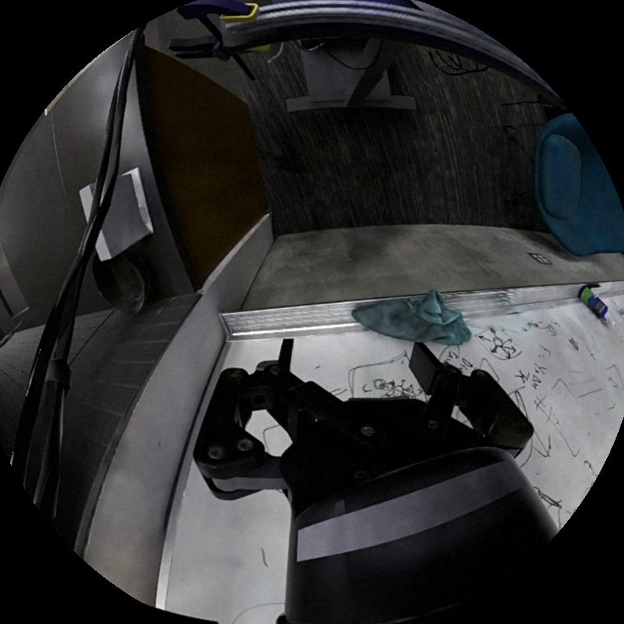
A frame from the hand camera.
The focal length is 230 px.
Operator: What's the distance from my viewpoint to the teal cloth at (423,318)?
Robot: 40.5 centimetres.
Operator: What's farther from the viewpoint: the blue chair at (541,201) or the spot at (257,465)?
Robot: The blue chair at (541,201).
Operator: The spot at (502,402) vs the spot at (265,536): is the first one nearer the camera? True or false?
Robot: True.
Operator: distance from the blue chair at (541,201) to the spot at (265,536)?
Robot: 149.0 centimetres.
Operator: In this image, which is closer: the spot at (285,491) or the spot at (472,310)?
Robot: The spot at (285,491).
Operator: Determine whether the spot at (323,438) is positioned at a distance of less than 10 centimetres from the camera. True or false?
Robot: True.
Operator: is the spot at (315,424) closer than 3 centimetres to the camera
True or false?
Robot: False.
